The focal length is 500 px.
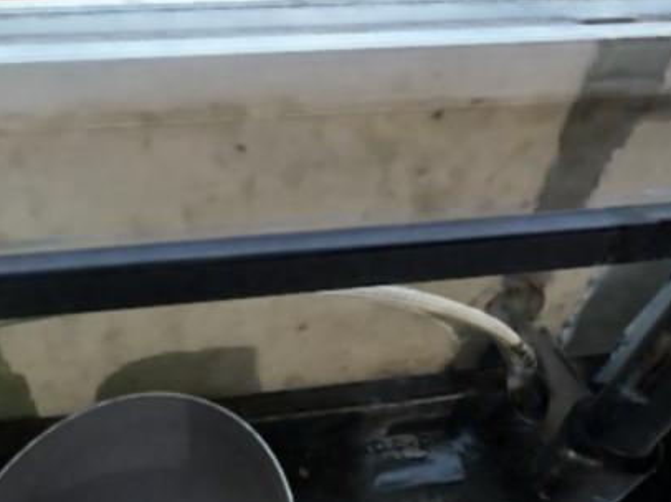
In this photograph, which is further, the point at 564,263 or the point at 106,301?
the point at 564,263

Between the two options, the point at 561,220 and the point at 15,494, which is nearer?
the point at 15,494

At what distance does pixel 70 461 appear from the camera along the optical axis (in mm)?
157

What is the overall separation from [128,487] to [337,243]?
12.5 cm

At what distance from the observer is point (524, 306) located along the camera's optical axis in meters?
0.269

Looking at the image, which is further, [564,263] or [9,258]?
[564,263]

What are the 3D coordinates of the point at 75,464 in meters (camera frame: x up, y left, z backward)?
(-0.072, 0.088, -0.159)

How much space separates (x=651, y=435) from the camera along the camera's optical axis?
0.624ft

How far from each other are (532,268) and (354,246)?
0.069 m

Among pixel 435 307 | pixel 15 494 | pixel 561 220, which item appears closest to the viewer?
pixel 15 494

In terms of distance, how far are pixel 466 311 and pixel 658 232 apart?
7.1cm

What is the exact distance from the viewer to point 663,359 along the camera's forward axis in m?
0.170

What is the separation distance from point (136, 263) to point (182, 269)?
14 millimetres

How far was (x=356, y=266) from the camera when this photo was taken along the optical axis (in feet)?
0.552

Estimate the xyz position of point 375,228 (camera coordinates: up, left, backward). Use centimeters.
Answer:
(0.7, -1.3, -17.1)

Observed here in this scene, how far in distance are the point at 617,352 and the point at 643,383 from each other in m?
0.105

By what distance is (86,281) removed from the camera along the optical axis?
0.148 meters

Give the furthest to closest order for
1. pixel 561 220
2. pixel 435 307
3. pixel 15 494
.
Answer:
1. pixel 435 307
2. pixel 561 220
3. pixel 15 494

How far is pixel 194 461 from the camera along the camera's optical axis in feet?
0.590

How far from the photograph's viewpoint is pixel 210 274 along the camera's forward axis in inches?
6.17

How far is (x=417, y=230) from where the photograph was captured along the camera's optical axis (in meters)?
0.173

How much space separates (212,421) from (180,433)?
16 mm

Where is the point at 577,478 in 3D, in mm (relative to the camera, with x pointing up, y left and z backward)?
(-94, -99, -215)
